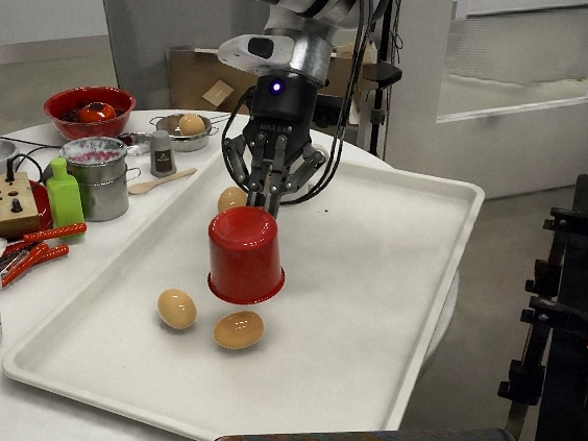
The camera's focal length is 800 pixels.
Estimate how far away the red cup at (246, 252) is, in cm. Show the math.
Physical size: about 11.4 cm
Edge pixels: (246, 206), (246, 305)
Size in the image = 305 - 206 = 99 px
Depth = focal length * physical size / size in the image = 800 * 11.4 / 99 = 92.1 cm
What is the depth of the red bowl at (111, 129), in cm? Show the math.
Physical size: about 14.6 cm
Edge pixels: (47, 115), (131, 110)
Size in the image = sqrt((131 - 47)^2 + (115 - 110)^2) = 84 px
Depth = focal length * physical size / size in the image = 800 * 14.6 / 84 = 139.0 cm
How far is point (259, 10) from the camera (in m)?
1.969
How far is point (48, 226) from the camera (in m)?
1.169
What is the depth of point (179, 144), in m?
1.399
